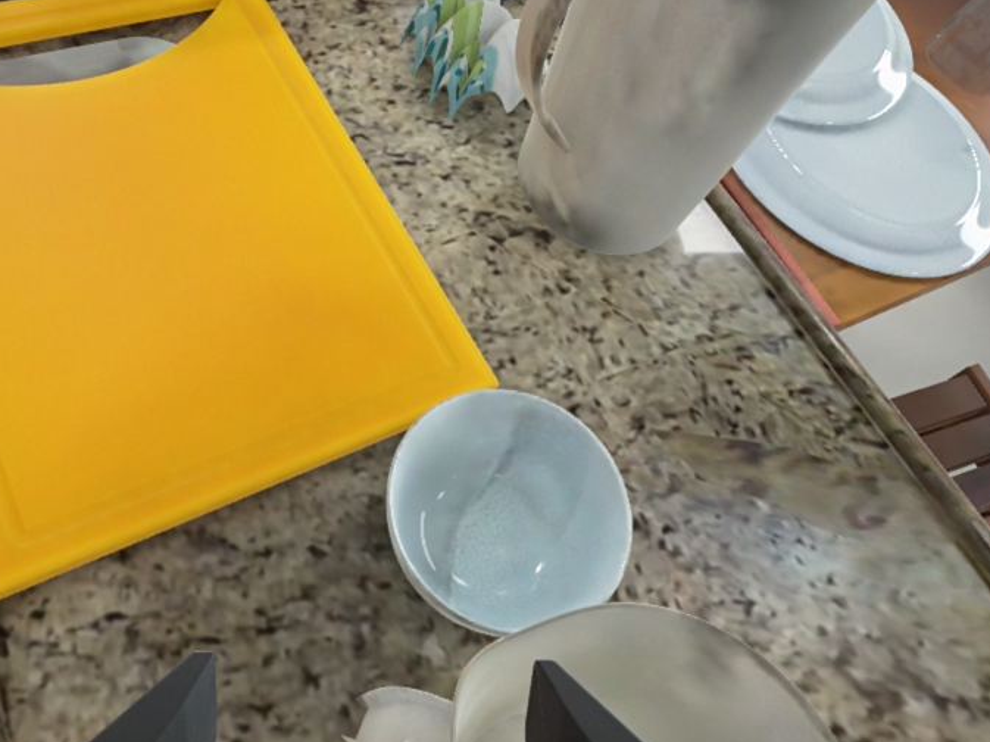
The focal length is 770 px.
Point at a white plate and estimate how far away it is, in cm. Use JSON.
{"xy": [909, 223], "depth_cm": 60.9}
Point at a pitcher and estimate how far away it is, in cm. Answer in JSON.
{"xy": [630, 127], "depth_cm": 45.1}
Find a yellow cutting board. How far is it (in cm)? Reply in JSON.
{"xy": [78, 243], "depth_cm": 46.5}
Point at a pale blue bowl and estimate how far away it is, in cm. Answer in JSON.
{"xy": [465, 483], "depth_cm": 44.5}
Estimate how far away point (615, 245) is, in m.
0.54
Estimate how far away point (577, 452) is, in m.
0.42
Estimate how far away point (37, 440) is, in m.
0.41
